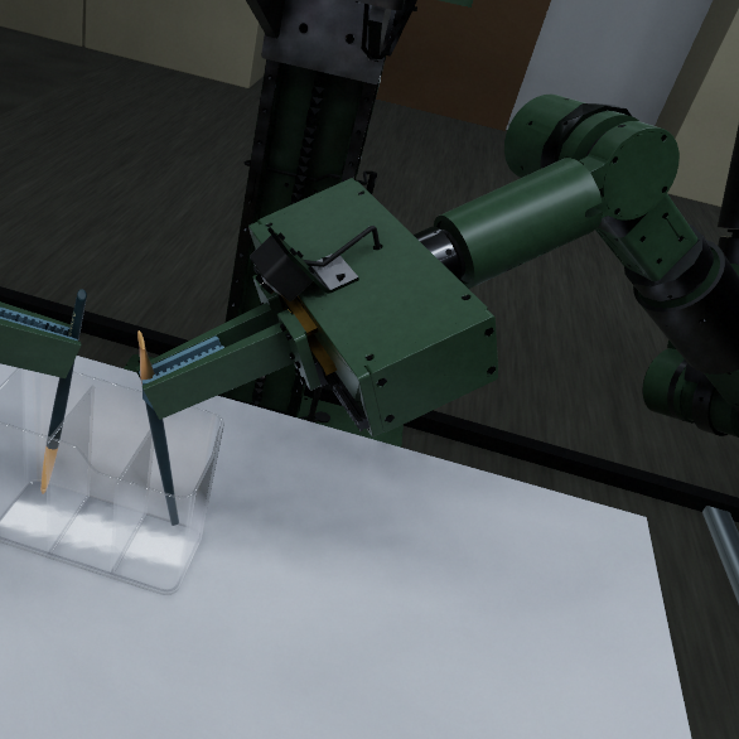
**Please tell me the depth of the spot at pixel (438, 283) as seen from the camera. I need it in centimetres. Answer in JSON.**
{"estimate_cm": 38.5}

**From this vantage point, how far off is the spot at pixel (542, 252)? I need it in centimetres. Answer in JSON.**
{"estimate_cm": 43.8}

**Compare the spot at pixel (494, 584) with the spot at pixel (67, 571): which one is closer to the camera? Answer in JSON.**
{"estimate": "spot at pixel (67, 571)"}

**From this vantage point, how far off is the spot at pixel (120, 593)? I need it in centimetres. Answer in JSON.**
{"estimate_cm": 44.0}

**Distance of the spot at pixel (438, 283) relative to the spot at pixel (542, 252)? I need it in centimetres. Answer in JSON.**
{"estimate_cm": 8.3}

**I wonder if the spot at pixel (315, 719) is further away from the camera than the spot at pixel (708, 502). Answer in JSON.**
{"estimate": false}

**Estimate, in the real 3D scene, the distance from the spot at pixel (67, 571) to the spot at pixel (494, 584). I need it in centimetres. Answer in JSON.**
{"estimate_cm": 28.2}

